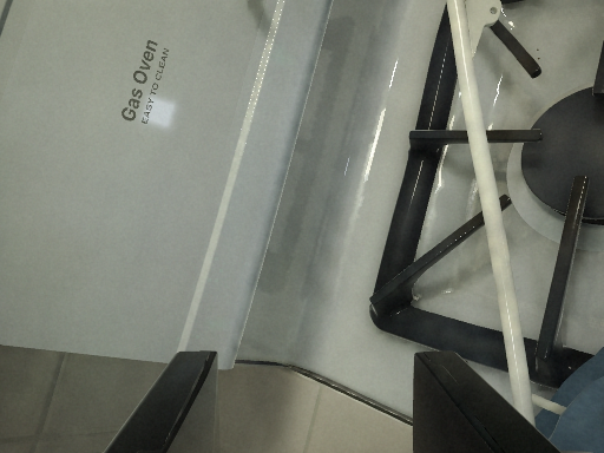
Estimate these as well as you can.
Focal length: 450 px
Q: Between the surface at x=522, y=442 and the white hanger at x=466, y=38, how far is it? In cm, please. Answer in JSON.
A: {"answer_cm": 18.9}
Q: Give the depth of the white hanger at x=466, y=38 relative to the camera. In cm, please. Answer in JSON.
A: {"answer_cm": 19.7}
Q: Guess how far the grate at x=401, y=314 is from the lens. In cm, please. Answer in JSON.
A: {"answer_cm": 29.8}
